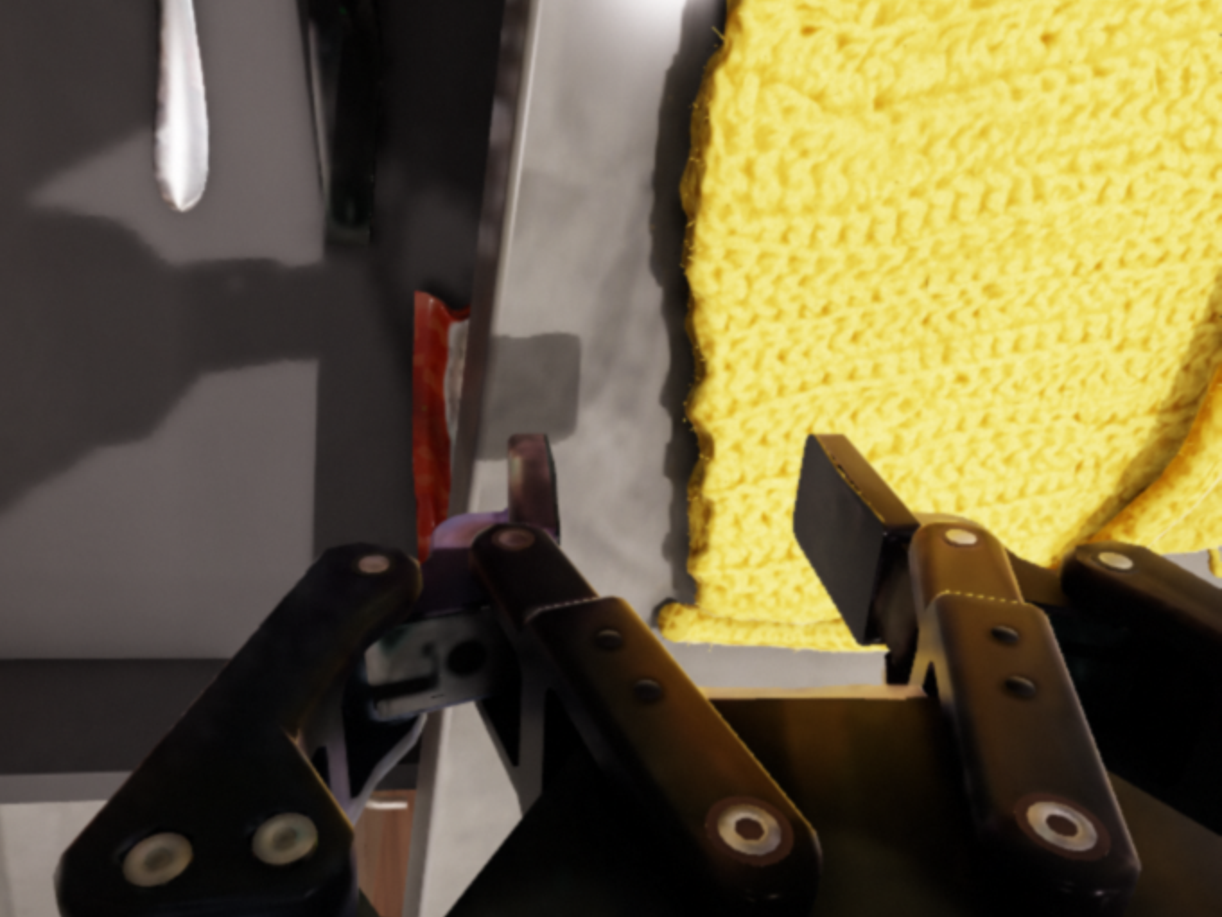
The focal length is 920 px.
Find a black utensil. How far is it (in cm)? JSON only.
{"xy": [343, 83], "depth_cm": 31.6}
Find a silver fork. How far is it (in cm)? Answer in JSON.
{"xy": [182, 171], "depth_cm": 32.4}
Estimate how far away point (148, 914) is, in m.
0.071
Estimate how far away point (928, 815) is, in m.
0.085
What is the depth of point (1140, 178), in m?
0.230
